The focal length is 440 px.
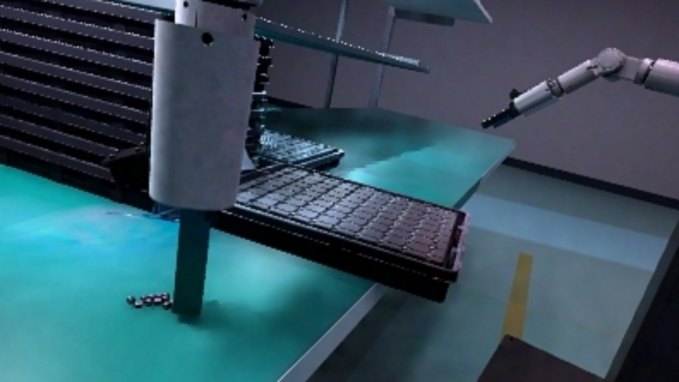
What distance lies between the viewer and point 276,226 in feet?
1.44

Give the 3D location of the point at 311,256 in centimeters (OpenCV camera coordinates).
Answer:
(-2.9, 6.7, 43.9)

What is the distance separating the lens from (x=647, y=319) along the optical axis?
687 mm

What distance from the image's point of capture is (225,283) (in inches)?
14.58

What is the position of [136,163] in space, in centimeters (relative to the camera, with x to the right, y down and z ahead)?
(-12.7, -1.6, 27.5)

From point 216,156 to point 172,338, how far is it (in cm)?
14.7

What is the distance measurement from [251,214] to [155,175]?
23.0cm

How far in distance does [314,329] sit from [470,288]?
1.90 meters

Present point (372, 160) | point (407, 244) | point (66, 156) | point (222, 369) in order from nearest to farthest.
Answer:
1. point (222, 369)
2. point (407, 244)
3. point (66, 156)
4. point (372, 160)

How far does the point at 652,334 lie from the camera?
0.68 meters

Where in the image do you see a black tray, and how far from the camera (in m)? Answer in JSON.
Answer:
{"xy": [383, 262], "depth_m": 0.416}

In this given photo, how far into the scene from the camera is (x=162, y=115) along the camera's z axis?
0.688ft

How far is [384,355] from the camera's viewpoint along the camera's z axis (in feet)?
4.76

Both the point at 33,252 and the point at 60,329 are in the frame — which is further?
the point at 33,252

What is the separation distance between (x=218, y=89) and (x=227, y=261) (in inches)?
9.32

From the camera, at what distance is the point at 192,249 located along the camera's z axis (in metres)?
0.30

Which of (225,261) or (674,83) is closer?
(225,261)

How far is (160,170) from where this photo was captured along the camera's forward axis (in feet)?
0.71
